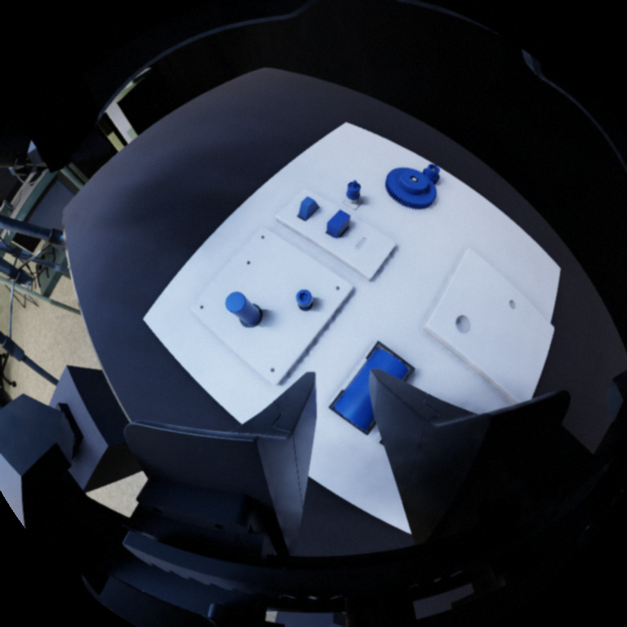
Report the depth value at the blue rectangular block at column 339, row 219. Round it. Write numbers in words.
twenty-two centimetres
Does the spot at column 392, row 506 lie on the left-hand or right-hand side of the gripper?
right
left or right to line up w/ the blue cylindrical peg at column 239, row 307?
left
